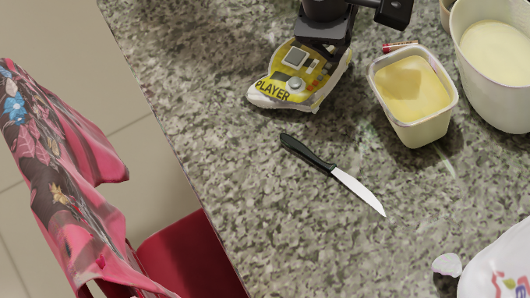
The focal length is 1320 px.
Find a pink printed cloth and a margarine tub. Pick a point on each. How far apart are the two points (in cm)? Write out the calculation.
Pink printed cloth: at (33, 124), depth ≈ 163.3 cm
Margarine tub: at (408, 101), depth ≈ 171.5 cm
Gap in the image plane ≈ 47.4 cm
Depth gap = 171.5 - 163.3 = 8.2 cm
Straight-line distance = sqrt(gap in the image plane^2 + depth gap^2) = sqrt(47.4^2 + 8.2^2) = 48.1 cm
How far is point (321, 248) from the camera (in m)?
1.678
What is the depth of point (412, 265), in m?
1.643
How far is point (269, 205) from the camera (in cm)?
172.8
